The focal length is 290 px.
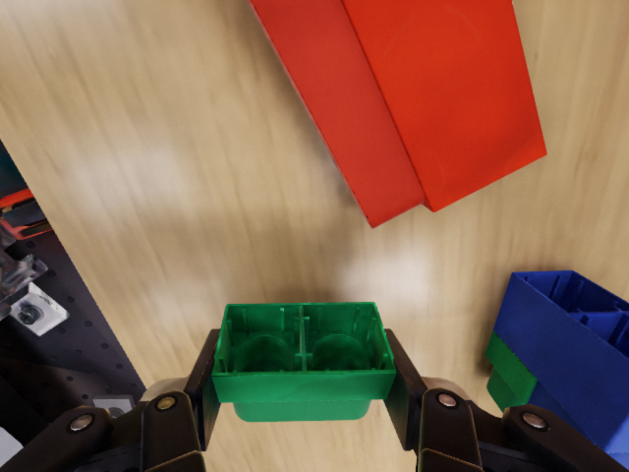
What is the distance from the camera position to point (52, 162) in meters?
0.113

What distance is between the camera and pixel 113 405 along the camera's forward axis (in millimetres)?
256

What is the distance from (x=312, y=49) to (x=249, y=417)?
0.435ft

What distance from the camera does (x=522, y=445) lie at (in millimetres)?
71

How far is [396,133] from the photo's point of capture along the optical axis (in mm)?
92

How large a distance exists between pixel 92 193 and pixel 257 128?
0.262 feet

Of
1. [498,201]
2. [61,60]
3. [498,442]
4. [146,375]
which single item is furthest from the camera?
[146,375]

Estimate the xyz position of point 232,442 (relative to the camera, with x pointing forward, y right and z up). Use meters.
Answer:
(0.198, -0.060, -0.147)

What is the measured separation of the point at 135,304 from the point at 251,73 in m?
0.128

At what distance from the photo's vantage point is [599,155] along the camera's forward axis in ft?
0.433

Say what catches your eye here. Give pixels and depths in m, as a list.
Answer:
- green toy brick [307,346]: 0.123 m

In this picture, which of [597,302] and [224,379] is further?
[597,302]

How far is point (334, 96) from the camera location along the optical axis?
86mm

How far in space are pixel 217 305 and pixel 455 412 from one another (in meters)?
0.115

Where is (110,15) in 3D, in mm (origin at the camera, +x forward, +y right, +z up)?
(95, -73, 78)

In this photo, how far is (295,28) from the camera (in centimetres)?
7.8

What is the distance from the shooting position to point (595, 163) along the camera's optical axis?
13.3cm

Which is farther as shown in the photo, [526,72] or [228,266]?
[228,266]
